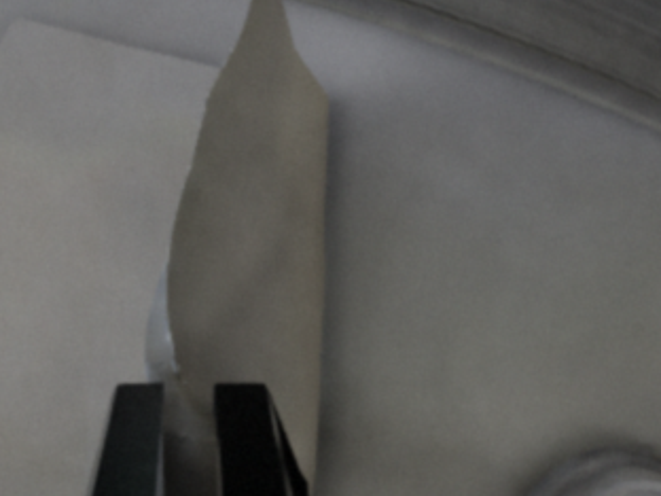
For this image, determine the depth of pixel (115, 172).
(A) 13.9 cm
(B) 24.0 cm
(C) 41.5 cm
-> B
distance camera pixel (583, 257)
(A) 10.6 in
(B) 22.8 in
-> A
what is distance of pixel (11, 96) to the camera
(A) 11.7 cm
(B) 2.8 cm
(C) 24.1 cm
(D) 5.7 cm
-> C
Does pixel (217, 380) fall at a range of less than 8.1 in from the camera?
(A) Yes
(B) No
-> A
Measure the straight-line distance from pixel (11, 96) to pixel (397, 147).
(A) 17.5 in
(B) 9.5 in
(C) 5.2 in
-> C
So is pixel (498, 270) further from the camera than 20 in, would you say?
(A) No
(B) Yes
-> A
